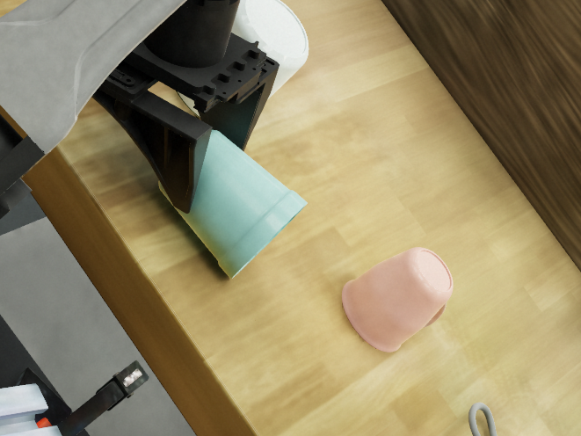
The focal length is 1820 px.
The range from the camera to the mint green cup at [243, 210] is 1.22 m.
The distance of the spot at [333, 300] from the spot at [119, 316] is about 0.19 m.
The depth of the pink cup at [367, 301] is 1.33 m.
